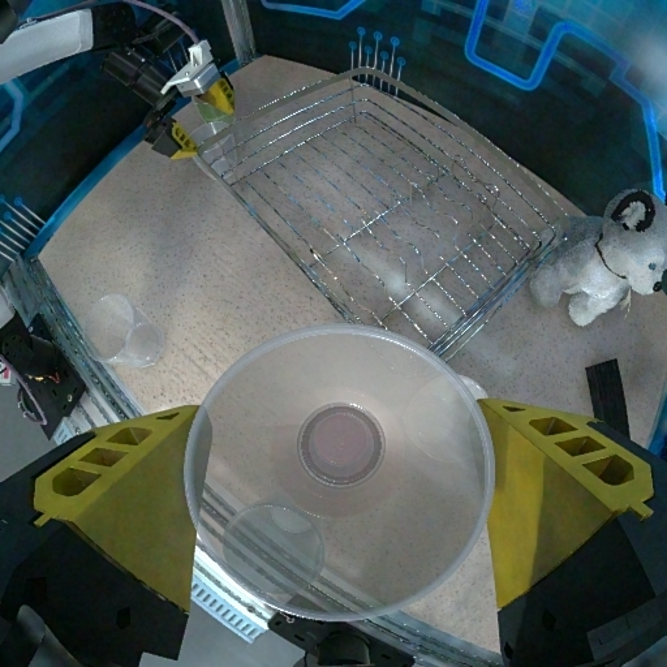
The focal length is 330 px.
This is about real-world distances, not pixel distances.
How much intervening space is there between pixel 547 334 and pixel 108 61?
707 mm

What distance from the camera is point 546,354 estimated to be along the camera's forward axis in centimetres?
39.1

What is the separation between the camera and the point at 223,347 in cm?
40.4

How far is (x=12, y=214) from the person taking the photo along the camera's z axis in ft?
1.332

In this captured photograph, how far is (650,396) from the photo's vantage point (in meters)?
0.364

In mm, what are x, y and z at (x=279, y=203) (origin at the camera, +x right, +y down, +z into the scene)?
(-81, -193, 460)

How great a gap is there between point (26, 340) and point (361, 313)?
0.470 meters

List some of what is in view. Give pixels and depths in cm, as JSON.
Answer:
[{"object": "silver wire dish rack", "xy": [218, 134], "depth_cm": 36.7}, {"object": "clear cup", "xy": [383, 469], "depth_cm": 18.7}, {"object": "colourless small cup", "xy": [129, 340], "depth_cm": 31.5}]

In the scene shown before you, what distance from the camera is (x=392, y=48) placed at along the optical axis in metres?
0.437

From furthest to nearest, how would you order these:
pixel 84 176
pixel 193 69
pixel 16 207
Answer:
pixel 84 176, pixel 16 207, pixel 193 69

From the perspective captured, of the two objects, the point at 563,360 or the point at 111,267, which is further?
the point at 111,267

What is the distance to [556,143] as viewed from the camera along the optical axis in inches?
15.67

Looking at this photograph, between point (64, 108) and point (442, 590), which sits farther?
point (64, 108)

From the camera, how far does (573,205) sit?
460 mm

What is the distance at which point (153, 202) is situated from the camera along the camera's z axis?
474 millimetres

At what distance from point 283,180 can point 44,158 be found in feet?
1.664

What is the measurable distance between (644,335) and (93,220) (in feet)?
3.324

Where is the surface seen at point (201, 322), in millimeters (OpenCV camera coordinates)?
(-176, -15, 414)
